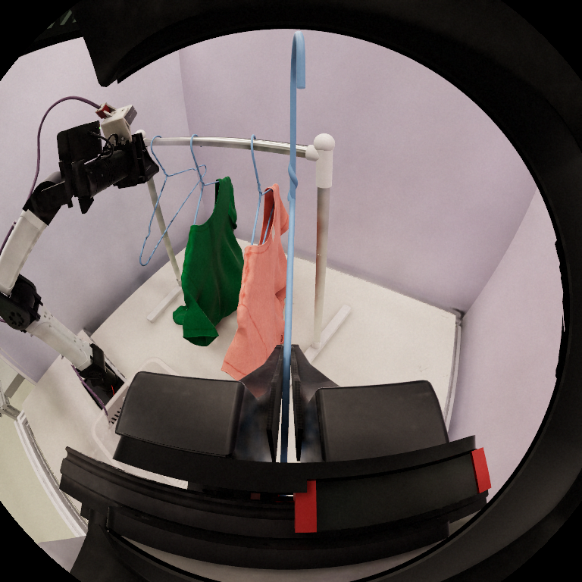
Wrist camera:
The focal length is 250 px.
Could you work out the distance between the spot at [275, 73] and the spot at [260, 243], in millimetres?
around 528 millimetres
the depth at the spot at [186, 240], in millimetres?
around 1041 millimetres
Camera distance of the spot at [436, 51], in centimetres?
around 0.9 centimetres
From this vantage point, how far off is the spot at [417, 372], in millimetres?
around 608 millimetres
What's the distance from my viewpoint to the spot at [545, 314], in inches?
around 11.6 inches
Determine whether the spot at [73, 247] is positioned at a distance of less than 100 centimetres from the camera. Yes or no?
yes
